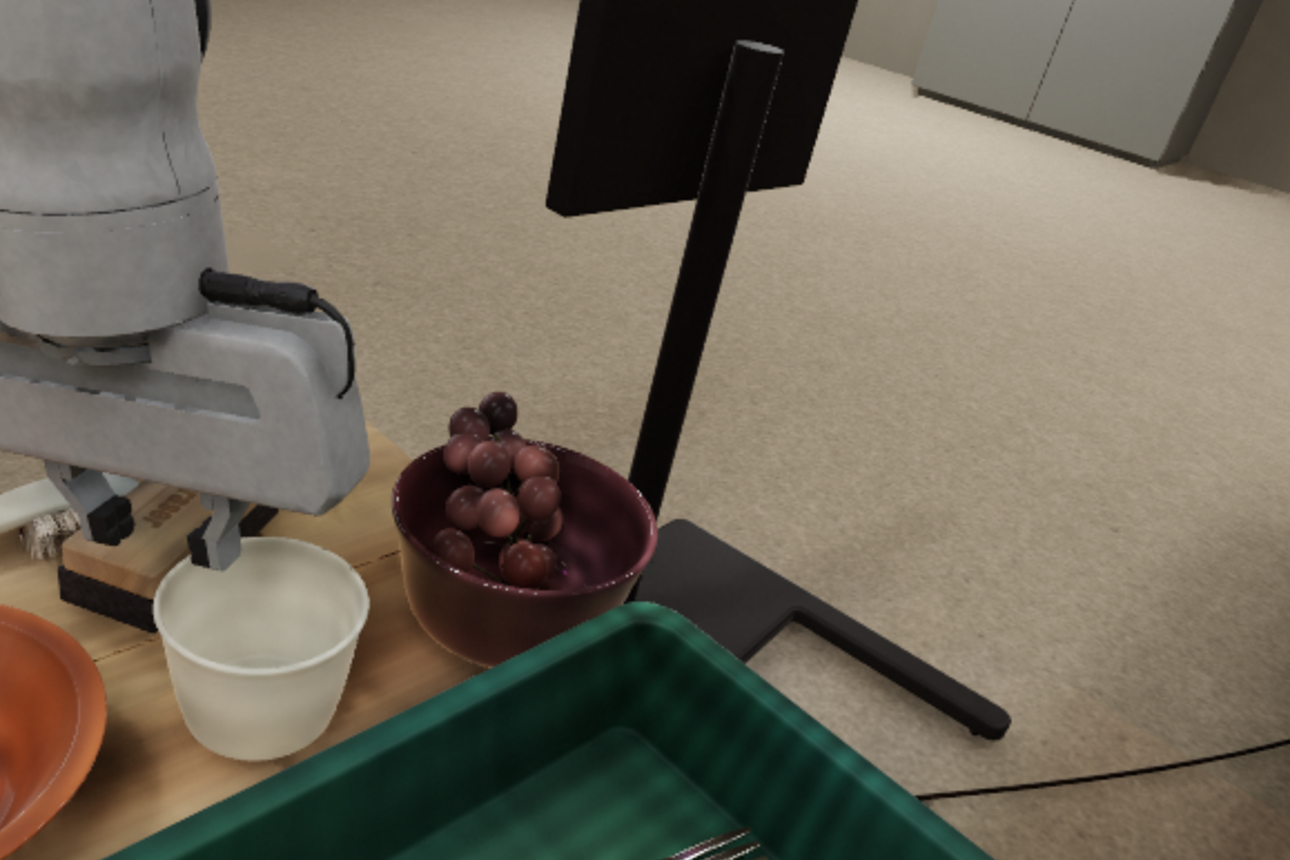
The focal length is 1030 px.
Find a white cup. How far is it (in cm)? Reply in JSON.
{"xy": [230, 647], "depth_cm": 51.9}
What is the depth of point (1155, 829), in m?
1.159
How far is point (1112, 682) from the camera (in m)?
1.373
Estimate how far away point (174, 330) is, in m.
0.391
